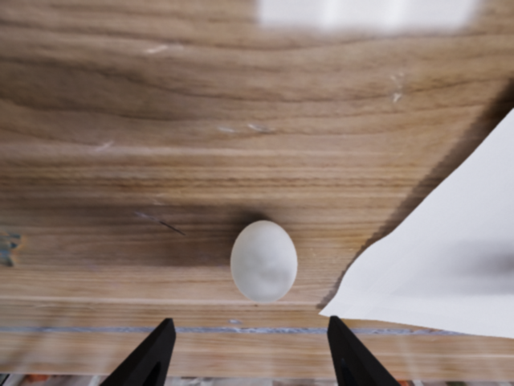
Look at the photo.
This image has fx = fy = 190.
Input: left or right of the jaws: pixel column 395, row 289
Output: Right
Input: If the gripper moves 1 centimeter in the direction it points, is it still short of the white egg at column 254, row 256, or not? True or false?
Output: True
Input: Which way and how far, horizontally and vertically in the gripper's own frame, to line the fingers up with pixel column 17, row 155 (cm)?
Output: Left 13.4 centimeters / up 7.4 centimeters
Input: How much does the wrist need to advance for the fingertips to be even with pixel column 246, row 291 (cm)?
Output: 2.2 centimeters
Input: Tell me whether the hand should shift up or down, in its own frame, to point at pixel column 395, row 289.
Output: Down
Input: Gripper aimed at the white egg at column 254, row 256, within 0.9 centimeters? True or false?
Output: False
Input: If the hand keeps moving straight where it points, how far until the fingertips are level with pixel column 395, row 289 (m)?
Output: 0.078 meters
